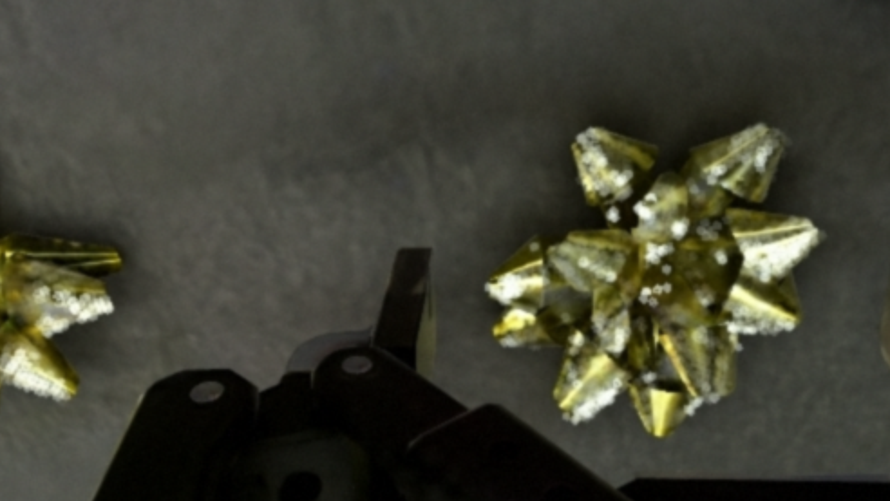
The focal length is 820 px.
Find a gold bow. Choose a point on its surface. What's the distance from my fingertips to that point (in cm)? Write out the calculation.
Where the fingertips would meet: pixel (652, 265), depth ≈ 16.9 cm
Gold bow: pixel (657, 248), depth ≈ 17.7 cm
Ahead = object depth − fingertip depth = 17.7 − 16.9 = 0.8 cm
Right of the fingertips ≈ 0.3 cm
Down from the fingertips ≈ -0.3 cm
Distance = √(ahead² + right² + down²) = √(0.8² + 0.3² + (-0.3)²) = 0.9 cm
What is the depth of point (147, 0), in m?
0.161
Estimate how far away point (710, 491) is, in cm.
9.3
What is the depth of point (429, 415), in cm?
9.9
